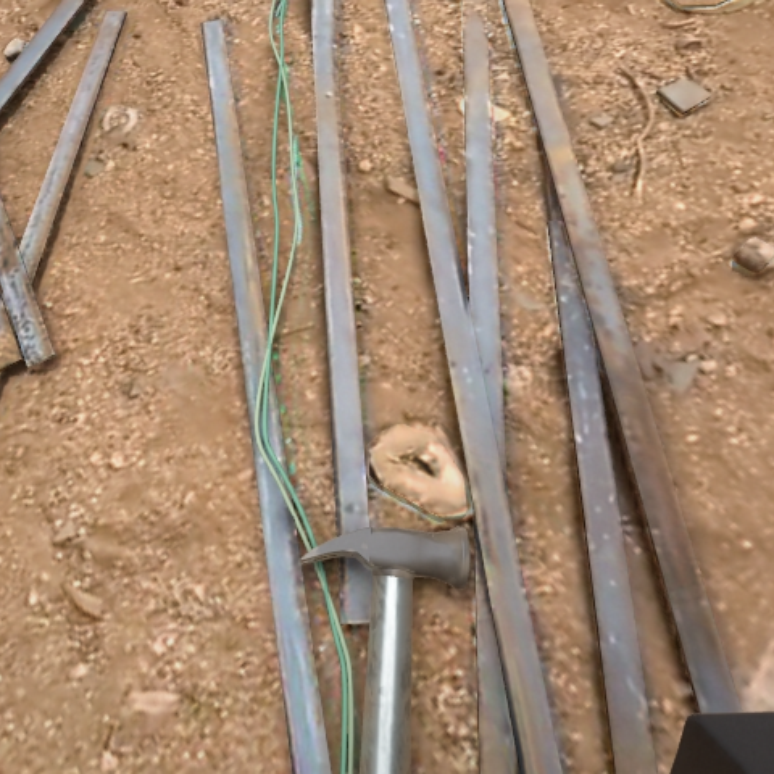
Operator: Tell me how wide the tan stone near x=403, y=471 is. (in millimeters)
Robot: 41 mm
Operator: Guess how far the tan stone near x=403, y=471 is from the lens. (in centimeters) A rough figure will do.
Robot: 32 cm
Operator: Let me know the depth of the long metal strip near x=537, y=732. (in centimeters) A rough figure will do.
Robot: 27 cm
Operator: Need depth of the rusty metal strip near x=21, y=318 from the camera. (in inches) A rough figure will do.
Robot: 15 in
